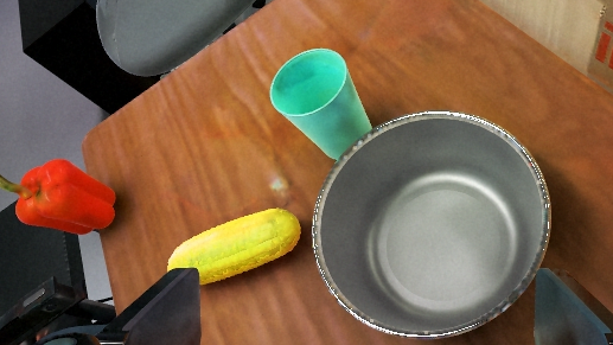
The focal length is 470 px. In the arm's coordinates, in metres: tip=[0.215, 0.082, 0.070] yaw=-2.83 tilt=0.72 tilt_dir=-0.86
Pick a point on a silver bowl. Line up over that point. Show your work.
Silver bowl: pixel (410, 268)
Going straight down, the gripper lands at: (430, 334)
Offset right in the picture ~ -0.019 m
Offset up in the picture ~ 0.044 m
Picture right, in the arm's axes = (cos(yaw), sin(yaw)) = (cos(-2.83), sin(-2.83)) = (-0.952, -0.307)
Picture up, in the arm's axes = (-sin(yaw), cos(yaw)) = (0.307, -0.952)
Move = offset right * picture right + offset up * picture up = -0.019 * (-0.952, -0.307) + 0.044 * (0.307, -0.952) = (0.032, -0.036) m
New position = tip + move = (0.215, 0.082) + (0.032, -0.036) = (0.247, 0.046) m
Length of the move = sqrt(0.032**2 + (-0.036)**2) = 0.048 m
Lined up before moving (within 0.02 m)? 0.048 >= 0.02, so no
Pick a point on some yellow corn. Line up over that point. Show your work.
Yellow corn: pixel (249, 235)
Going straight down, the gripper lands at: (430, 334)
Offset right in the picture ~ -0.110 m
Offset up in the picture ~ 0.065 m
Picture right, in the arm's axes = (cos(yaw), sin(yaw)) = (cos(-2.83), sin(-2.83)) = (-0.952, -0.307)
Picture up, in the arm's axes = (-sin(yaw), cos(yaw)) = (0.307, -0.952)
Move = offset right * picture right + offset up * picture up = -0.110 * (-0.952, -0.307) + 0.065 * (0.307, -0.952) = (0.125, -0.028) m
New position = tip + move = (0.215, 0.082) + (0.125, -0.028) = (0.340, 0.054) m
Length of the move = sqrt(0.125**2 + (-0.028)**2) = 0.128 m
Lined up before moving (within 0.02 m)? 0.128 >= 0.02, so no
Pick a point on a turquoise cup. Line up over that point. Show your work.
Turquoise cup: pixel (323, 115)
Going straight down, the gripper lands at: (430, 334)
Offset right in the picture ~ -0.053 m
Offset up in the picture ~ 0.120 m
Picture right, in the arm's axes = (cos(yaw), sin(yaw)) = (cos(-2.83), sin(-2.83)) = (-0.952, -0.307)
Picture up, in the arm's axes = (-sin(yaw), cos(yaw)) = (0.307, -0.952)
Move = offset right * picture right + offset up * picture up = -0.053 * (-0.952, -0.307) + 0.120 * (0.307, -0.952) = (0.087, -0.098) m
New position = tip + move = (0.215, 0.082) + (0.087, -0.098) = (0.302, -0.016) m
Length of the move = sqrt(0.087**2 + (-0.098)**2) = 0.131 m
Lined up before moving (within 0.02 m)? 0.131 >= 0.02, so no
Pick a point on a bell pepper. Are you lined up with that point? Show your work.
Bell pepper: pixel (57, 196)
Going straight down, the gripper lands at: (430, 334)
Offset right in the picture ~ -0.253 m
Offset up in the picture ~ 0.104 m
Picture right, in the arm's axes = (cos(yaw), sin(yaw)) = (cos(-2.83), sin(-2.83)) = (-0.952, -0.307)
Picture up, in the arm's axes = (-sin(yaw), cos(yaw)) = (0.307, -0.952)
Move = offset right * picture right + offset up * picture up = -0.253 * (-0.952, -0.307) + 0.104 * (0.307, -0.952) = (0.273, -0.021) m
New position = tip + move = (0.215, 0.082) + (0.273, -0.021) = (0.488, 0.061) m
Length of the move = sqrt(0.273**2 + (-0.021)**2) = 0.274 m
Lined up (within 0.02 m)? 0.274 >= 0.02, so no
